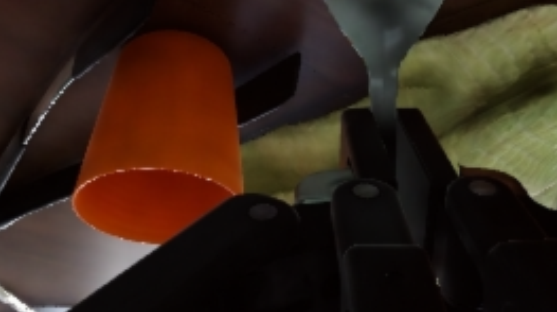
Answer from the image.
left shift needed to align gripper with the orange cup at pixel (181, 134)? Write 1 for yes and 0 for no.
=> 1
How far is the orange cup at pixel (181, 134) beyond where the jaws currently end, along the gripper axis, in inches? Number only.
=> 5.1
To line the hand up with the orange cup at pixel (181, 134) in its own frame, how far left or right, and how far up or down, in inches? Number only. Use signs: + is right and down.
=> [-2.4, 2.3]
